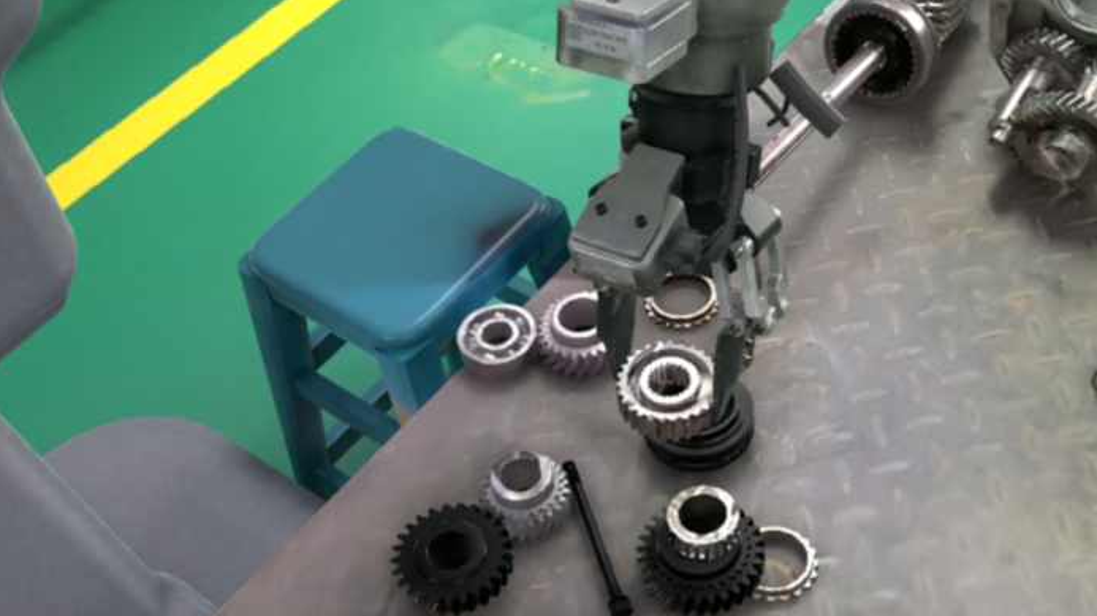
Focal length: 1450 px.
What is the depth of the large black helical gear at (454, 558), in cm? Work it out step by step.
Physical size: about 6.9 cm
Edges: (394, 576), (510, 542)
Apparent size = sqrt((510 - 394)^2 + (576 - 542)^2) = 121 px
Distance from the camera = focal length * physical size / apparent size = 1450 * 6.9 / 121 = 82.7 cm
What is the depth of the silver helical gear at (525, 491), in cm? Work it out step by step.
Physical size: about 5.2 cm
Edges: (497, 461), (558, 525)
Apparent size = sqrt((558 - 497)^2 + (525 - 461)^2) = 88 px
Distance from the camera = focal length * physical size / apparent size = 1450 * 5.2 / 88 = 85.7 cm
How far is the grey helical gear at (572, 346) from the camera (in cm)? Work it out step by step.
Physical size: about 5.1 cm
Edges: (563, 299), (578, 376)
Apparent size = sqrt((578 - 563)^2 + (376 - 299)^2) = 78 px
Distance from the camera = focal length * physical size / apparent size = 1450 * 5.1 / 78 = 94.8 cm
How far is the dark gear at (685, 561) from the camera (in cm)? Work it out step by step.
Physical size: about 7.0 cm
Edges: (636, 561), (764, 563)
Apparent size = sqrt((764 - 636)^2 + (563 - 561)^2) = 128 px
Distance from the camera = focal length * physical size / apparent size = 1450 * 7.0 / 128 = 79.3 cm
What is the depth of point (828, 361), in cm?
90.4
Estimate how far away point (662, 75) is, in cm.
62.2
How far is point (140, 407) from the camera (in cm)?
196.4
